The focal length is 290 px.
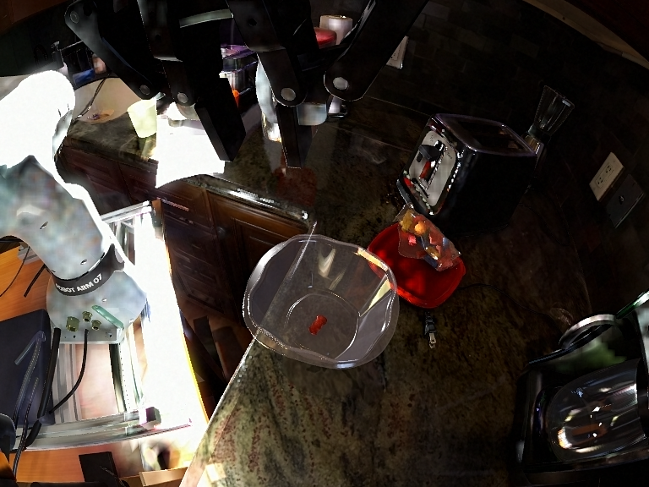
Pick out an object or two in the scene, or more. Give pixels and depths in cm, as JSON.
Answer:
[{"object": "white paper", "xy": [188, 160], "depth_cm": 58.6}, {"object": "black toaster", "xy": [457, 194], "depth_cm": 44.8}, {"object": "clear container", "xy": [293, 274], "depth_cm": 39.4}]

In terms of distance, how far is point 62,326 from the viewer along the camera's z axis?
0.344 metres

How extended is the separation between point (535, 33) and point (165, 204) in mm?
1201

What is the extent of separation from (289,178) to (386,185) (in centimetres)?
20.5

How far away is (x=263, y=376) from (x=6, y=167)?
1.167 ft

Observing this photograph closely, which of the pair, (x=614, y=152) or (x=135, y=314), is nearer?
(x=135, y=314)

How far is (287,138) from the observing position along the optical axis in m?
0.112

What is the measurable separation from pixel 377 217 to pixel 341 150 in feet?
0.737

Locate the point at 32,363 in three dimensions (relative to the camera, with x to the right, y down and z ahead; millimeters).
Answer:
(-476, 196, 272)

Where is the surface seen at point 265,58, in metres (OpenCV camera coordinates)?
(-0.018, -0.057, 0.076)

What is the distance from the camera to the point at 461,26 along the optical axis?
63.6 cm

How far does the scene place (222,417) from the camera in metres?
0.293

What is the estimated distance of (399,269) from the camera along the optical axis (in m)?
0.452

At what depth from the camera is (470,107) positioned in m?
0.819

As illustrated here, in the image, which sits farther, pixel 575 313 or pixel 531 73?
pixel 531 73

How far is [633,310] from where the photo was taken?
0.185 metres

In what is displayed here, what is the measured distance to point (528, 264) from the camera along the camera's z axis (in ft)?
1.675

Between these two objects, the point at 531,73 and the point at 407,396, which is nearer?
the point at 407,396
